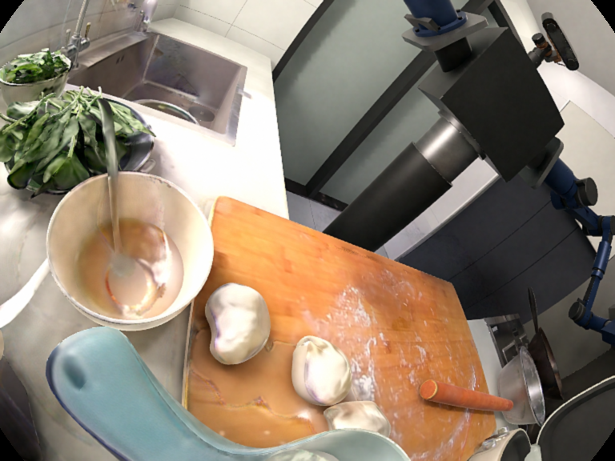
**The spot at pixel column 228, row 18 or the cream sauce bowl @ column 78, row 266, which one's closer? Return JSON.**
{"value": "cream sauce bowl @ column 78, row 266"}

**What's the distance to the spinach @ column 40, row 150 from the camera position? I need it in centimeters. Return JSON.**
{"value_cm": 12.9}

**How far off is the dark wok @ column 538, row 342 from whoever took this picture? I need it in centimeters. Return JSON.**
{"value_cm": 52.9}

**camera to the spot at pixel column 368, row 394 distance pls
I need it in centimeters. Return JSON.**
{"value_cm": 23.7}

